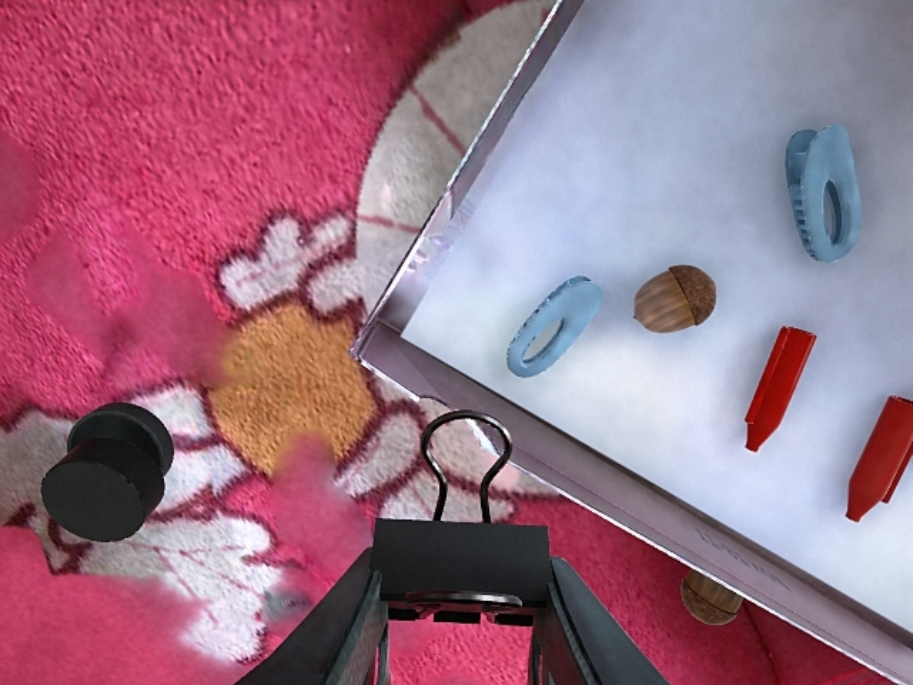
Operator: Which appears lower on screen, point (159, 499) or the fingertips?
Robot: The fingertips are lower in the frame.
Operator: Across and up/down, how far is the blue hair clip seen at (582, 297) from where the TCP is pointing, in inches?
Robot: Slide 1.3 in right and 1.2 in up.
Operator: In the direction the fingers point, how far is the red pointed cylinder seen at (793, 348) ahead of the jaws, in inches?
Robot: About 3.1 in, forward only.
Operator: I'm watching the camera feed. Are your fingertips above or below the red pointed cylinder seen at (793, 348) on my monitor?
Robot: In the picture, the fingertips are below the red pointed cylinder seen at (793, 348).
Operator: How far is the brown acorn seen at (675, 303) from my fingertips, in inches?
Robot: The fingertips are 3.8 in from the brown acorn seen at (675, 303).
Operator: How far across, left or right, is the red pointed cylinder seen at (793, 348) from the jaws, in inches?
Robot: Around 3.8 in right.
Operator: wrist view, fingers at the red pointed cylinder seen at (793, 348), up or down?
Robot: Shift up.
